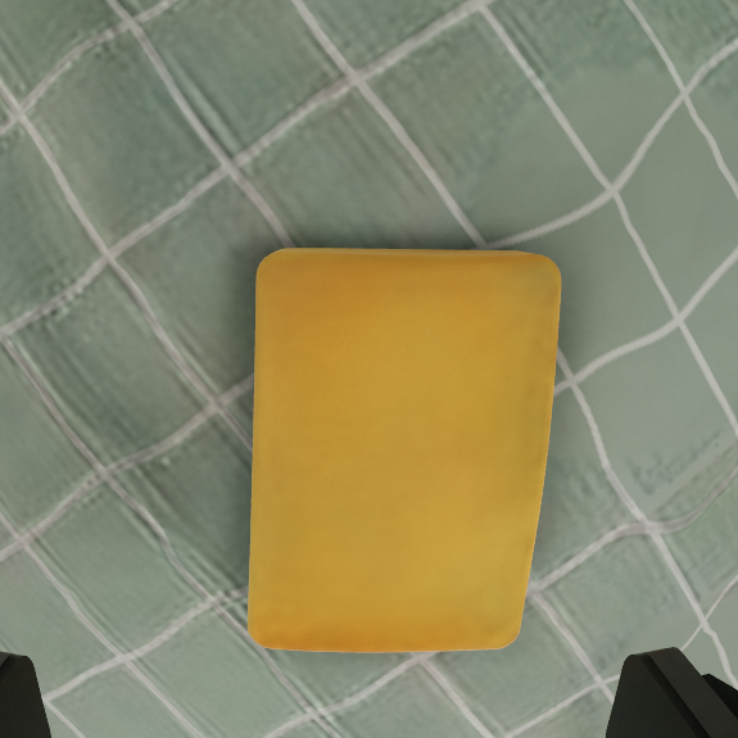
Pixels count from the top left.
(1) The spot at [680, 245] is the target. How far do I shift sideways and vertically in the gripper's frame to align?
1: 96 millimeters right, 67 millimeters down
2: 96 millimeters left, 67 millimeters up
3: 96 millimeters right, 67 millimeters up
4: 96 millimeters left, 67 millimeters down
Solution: 3
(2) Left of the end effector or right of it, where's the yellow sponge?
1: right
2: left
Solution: 1
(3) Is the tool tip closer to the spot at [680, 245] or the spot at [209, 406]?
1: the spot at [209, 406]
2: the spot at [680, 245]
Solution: 1
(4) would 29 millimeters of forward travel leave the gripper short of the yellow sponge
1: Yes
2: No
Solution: 1
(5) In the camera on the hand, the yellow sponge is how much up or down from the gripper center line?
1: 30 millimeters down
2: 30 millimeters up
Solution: 2
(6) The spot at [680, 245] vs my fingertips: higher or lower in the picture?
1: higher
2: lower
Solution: 1
